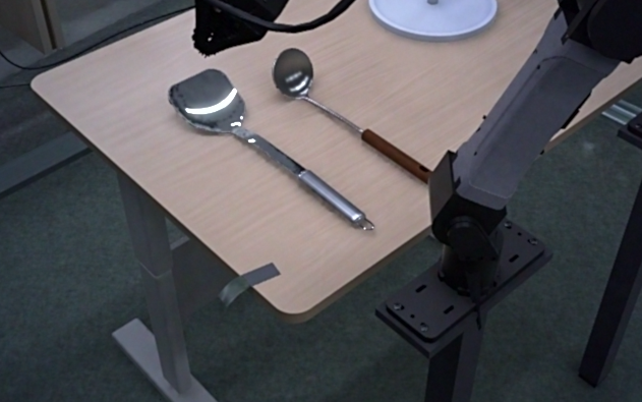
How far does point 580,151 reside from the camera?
208.7 centimetres

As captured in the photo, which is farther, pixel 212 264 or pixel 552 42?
pixel 212 264

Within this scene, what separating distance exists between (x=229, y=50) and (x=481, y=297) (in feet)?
1.973

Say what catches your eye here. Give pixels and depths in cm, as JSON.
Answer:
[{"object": "ladle", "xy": [290, 77], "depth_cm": 124.0}, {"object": "white utensil rack stand", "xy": [470, 8], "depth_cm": 138.6}, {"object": "metal utensil", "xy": [203, 103], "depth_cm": 119.5}]

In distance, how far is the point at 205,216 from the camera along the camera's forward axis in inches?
41.49

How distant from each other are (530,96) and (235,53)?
650 millimetres

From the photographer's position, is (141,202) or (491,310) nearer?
(141,202)

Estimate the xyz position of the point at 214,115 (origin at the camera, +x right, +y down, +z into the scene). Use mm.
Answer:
(-147, -118, 1189)

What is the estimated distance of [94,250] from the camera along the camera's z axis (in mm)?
1852

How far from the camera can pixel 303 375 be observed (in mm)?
1617

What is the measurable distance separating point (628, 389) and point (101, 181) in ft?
4.013

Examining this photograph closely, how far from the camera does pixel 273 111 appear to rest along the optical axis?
1.206 meters

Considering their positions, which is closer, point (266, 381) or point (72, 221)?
point (266, 381)

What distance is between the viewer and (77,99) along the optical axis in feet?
4.026

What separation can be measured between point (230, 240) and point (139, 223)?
28.2 centimetres

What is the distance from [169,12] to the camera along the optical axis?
2553 mm

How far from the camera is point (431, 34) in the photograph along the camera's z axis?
4.349 feet

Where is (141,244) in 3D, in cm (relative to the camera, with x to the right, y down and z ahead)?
(-26.8, 6.5, 129.7)
